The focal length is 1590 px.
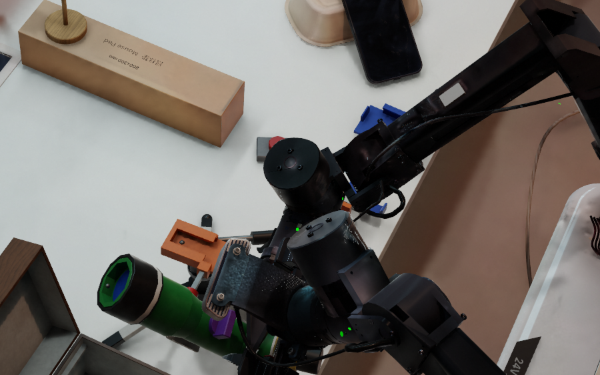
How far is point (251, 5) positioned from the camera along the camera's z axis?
218.3cm

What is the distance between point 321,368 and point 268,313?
1.413 ft

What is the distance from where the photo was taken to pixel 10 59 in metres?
2.098

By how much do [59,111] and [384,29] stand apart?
17.46 inches

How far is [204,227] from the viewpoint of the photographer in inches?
75.89

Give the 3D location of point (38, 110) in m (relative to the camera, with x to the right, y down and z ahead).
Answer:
(-0.338, -0.099, 2.047)

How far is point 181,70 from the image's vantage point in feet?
6.615

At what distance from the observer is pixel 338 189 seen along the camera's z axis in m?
1.676

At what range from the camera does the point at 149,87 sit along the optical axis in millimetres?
1998

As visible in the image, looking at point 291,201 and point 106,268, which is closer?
point 291,201

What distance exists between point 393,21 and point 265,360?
81.2 cm

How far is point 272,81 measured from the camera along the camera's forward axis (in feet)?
6.897

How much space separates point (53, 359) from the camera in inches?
68.17

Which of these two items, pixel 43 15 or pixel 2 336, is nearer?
pixel 2 336

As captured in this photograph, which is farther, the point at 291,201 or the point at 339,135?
the point at 339,135

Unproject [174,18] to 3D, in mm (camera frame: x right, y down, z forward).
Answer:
(-171, -230, 2159)

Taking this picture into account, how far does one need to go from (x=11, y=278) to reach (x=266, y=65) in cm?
60.9

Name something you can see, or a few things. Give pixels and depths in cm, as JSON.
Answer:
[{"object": "black phone", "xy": [381, 43], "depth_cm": 211.3}, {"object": "tit", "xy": [62, 23], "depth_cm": 203.8}, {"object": "brown cardboard box", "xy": [155, 82], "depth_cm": 200.2}]
